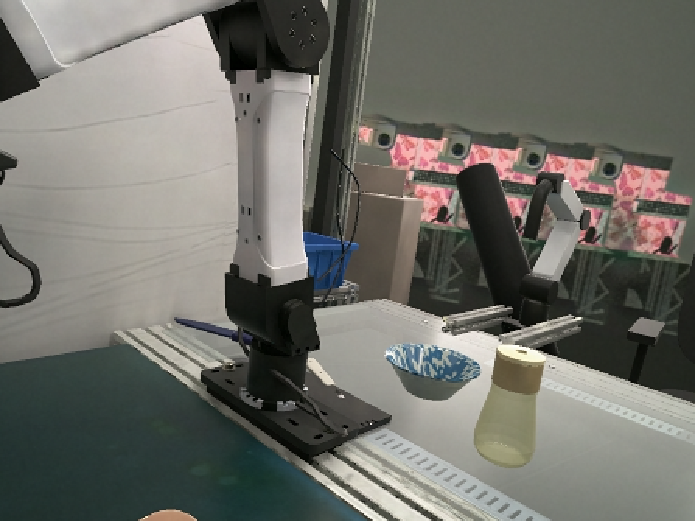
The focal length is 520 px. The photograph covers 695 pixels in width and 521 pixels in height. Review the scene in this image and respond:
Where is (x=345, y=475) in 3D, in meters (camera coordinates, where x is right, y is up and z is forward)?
(-0.002, -0.195, 0.475)

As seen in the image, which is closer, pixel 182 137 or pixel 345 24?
pixel 182 137

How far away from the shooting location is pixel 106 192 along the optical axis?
707 millimetres

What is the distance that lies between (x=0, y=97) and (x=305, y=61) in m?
0.232

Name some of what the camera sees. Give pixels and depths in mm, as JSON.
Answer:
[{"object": "translucent container", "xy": [493, 437], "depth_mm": 511}]

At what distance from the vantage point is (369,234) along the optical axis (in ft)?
7.179

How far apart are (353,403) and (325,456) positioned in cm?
10.4

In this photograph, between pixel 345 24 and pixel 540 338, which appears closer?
pixel 540 338

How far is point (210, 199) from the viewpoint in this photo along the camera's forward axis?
2.708 ft

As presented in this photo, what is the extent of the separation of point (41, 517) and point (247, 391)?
21.5 centimetres

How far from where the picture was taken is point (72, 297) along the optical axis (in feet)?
2.316

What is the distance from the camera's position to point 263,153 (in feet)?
1.526

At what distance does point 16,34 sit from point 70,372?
0.416 m

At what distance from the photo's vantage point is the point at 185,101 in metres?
0.759

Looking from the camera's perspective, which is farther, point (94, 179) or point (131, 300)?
point (131, 300)

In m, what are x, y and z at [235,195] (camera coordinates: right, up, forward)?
(-0.185, 0.108, 0.857)

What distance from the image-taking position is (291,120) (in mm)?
473

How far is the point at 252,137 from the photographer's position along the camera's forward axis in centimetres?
46.6
